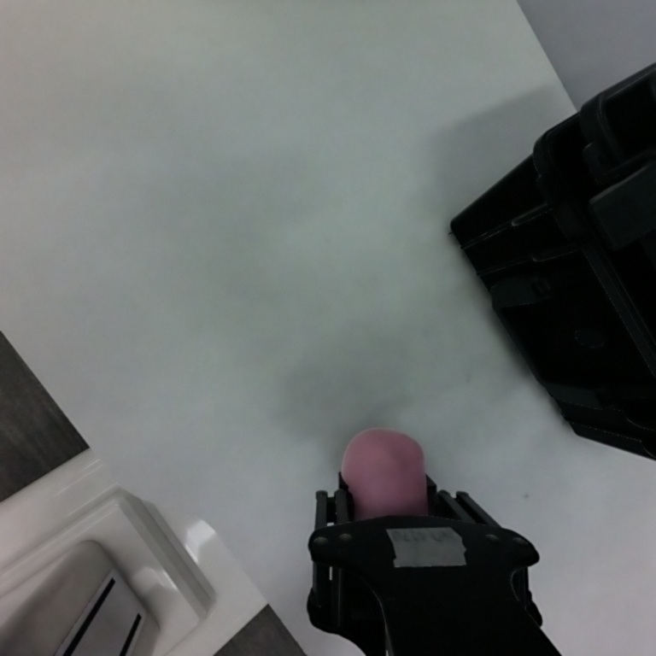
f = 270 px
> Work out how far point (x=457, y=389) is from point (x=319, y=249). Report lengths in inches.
6.9 inches
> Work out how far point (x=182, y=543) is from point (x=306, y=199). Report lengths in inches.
26.7 inches
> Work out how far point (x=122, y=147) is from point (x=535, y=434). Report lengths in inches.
16.8 inches
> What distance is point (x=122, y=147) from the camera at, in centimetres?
18.8 centimetres
